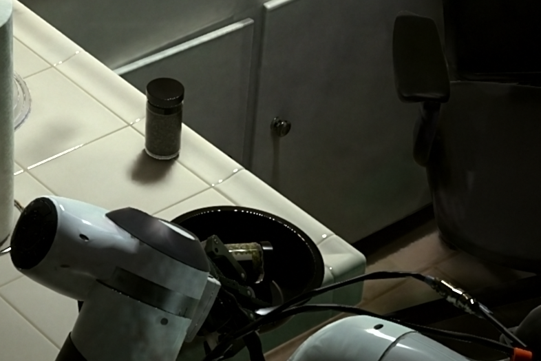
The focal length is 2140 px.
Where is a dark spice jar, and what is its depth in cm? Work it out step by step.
Pixel: (166, 129)
Edge pixels: (145, 128), (181, 129)
Size in the image = sqrt((181 - 145)^2 + (129 - 128)^2) = 36 px
Physical size: about 4.2 cm
Depth = focal length * physical size / size in the image = 2140 * 4.2 / 36 = 249.7 cm
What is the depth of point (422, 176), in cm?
377.7
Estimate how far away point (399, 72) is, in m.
3.149
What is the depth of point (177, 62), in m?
3.193
